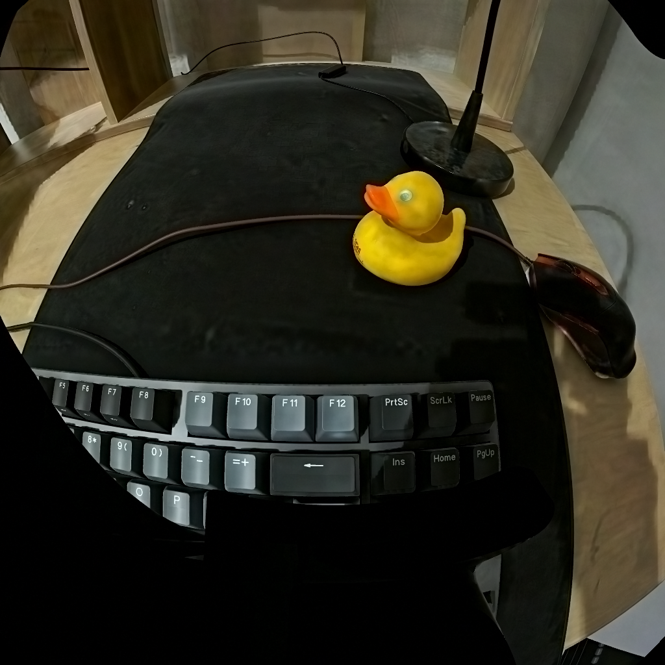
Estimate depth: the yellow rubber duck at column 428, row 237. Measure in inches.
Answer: 7.2 inches.
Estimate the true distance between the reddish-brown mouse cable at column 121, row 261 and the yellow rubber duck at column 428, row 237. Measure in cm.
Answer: 22.4 centimetres.
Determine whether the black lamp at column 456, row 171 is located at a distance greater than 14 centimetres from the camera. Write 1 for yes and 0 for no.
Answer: 1
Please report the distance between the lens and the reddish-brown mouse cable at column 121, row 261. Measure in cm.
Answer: 19.6 centimetres.
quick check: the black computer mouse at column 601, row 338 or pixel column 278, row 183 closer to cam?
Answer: The black computer mouse at column 601, row 338.
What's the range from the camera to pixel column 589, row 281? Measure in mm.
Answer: 166 millimetres.
